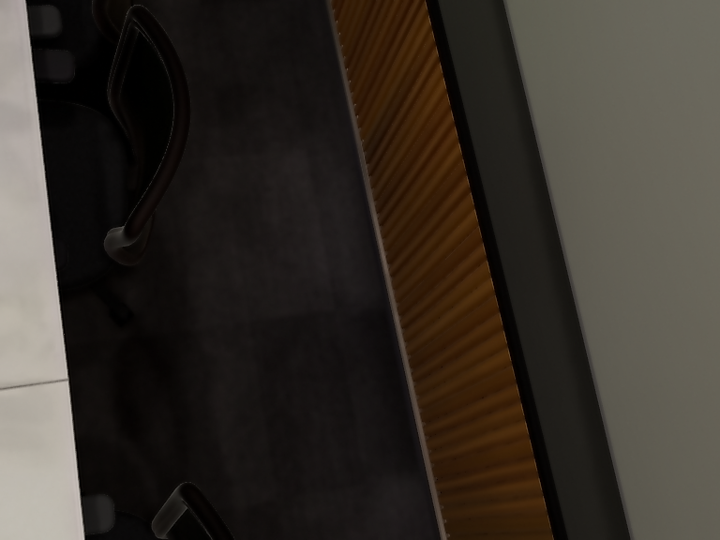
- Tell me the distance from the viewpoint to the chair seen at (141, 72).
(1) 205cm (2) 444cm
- 1
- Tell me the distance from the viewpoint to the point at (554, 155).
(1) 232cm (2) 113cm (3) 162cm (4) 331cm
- 3
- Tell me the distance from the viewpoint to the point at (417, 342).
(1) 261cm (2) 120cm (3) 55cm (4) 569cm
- 1
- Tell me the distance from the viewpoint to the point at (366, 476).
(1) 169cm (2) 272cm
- 2
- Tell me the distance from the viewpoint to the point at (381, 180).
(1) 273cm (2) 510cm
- 1
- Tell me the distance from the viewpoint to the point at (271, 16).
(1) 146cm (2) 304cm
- 2
